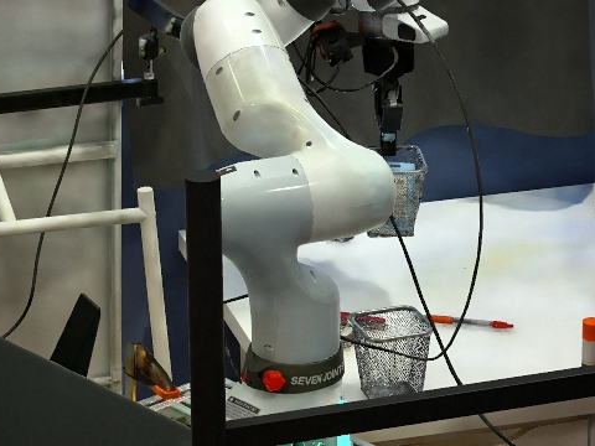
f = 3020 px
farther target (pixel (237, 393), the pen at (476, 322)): The pen at (476, 322).
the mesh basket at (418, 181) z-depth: 4.38 meters.
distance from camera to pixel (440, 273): 4.53 meters.
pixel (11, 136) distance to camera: 4.28 meters.
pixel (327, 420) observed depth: 3.25 meters.
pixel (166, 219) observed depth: 4.69 meters.
